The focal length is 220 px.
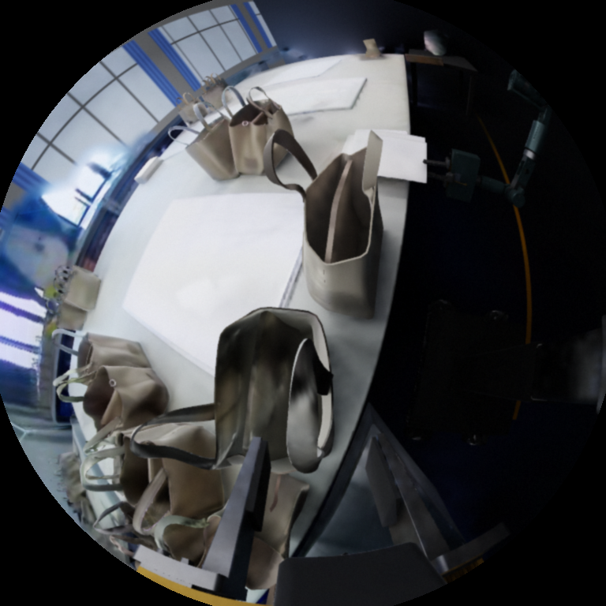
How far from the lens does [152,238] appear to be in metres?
0.893

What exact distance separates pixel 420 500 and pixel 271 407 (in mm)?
324

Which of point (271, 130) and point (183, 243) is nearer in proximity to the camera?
point (271, 130)

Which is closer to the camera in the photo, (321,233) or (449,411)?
(321,233)

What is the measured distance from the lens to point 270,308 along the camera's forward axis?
27.3cm

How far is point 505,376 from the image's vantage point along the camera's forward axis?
37.8 cm

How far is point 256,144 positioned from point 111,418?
3.421ft

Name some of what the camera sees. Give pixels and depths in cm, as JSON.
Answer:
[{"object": "beige tote bag", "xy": [283, 403], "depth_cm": 37.7}]

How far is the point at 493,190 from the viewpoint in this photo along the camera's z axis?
1.333 feet

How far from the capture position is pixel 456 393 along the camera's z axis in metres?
0.729

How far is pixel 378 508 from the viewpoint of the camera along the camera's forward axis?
62 mm

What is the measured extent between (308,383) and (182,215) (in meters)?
1.021

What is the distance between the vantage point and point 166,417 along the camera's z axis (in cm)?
19.4

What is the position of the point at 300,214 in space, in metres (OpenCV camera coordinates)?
(-0.008, -0.267, 0.618)

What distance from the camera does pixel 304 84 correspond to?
3.431 feet

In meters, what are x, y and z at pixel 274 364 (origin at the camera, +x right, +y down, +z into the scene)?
(-0.047, 0.099, 0.343)

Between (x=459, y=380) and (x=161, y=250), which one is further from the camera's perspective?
(x=161, y=250)

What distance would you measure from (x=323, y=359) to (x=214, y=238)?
0.631 m
